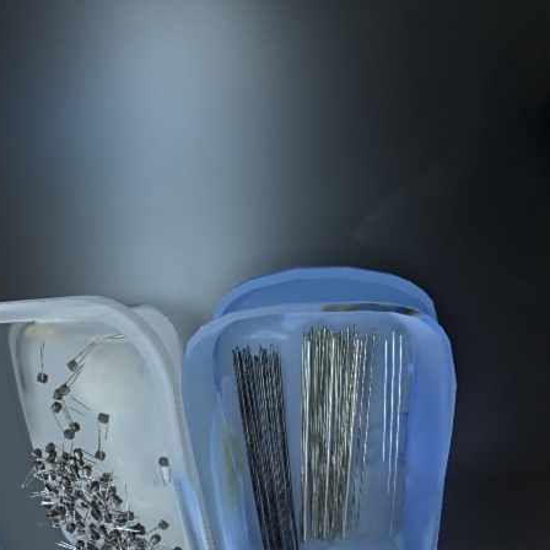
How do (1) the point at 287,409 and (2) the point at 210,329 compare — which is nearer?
(2) the point at 210,329

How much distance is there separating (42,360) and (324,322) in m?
0.116

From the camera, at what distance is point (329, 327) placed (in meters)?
0.137

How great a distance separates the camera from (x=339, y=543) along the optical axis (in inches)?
5.84

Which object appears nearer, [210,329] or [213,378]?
[210,329]

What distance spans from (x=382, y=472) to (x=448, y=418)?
51 mm

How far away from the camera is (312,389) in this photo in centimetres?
14.0

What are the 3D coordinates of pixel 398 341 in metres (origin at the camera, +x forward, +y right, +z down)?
(0.136, 0.044, 0.023)

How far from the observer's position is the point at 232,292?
0.134m

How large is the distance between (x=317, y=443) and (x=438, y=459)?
46 mm

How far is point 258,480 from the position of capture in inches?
5.76

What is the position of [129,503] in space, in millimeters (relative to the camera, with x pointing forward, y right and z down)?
(153, -69, 100)

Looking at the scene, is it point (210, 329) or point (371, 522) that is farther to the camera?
point (371, 522)

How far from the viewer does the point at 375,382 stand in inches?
5.45

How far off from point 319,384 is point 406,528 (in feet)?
0.253

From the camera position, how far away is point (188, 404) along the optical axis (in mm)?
112

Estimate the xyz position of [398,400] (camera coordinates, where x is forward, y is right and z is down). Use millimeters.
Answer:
(136, 45, 45)

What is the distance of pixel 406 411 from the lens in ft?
0.450

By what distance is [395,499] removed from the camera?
144 millimetres

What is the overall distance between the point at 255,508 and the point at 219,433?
4.6 cm

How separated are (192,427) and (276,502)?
61 mm
